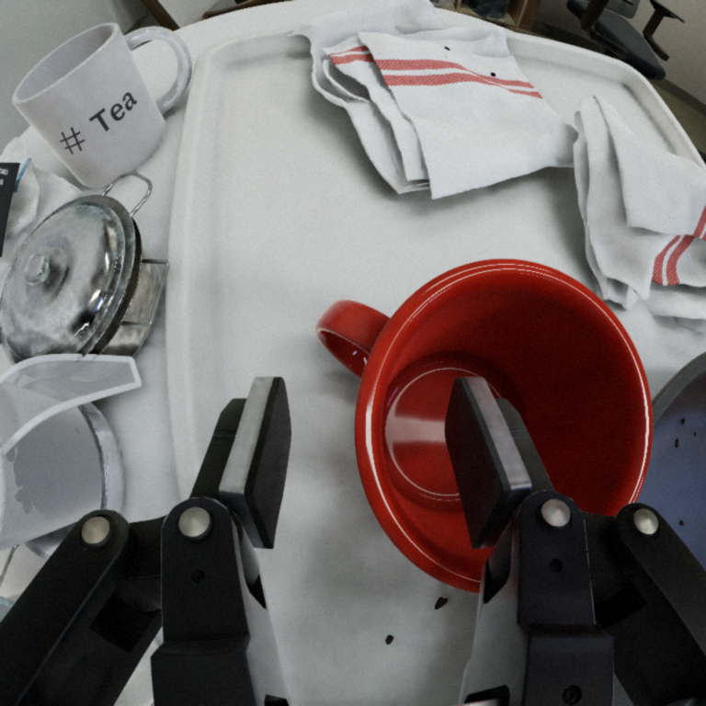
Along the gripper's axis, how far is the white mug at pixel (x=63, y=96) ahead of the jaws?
4.1 inches.
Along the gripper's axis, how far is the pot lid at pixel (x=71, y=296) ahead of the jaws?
1.8 inches.
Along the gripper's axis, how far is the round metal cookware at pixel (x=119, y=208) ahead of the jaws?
3.5 inches.
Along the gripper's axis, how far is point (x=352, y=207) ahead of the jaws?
5.1 inches.
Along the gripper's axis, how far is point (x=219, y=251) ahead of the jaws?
4.2 inches.
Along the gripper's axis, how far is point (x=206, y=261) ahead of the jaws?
3.7 inches.
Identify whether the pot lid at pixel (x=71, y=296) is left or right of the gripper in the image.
Left.
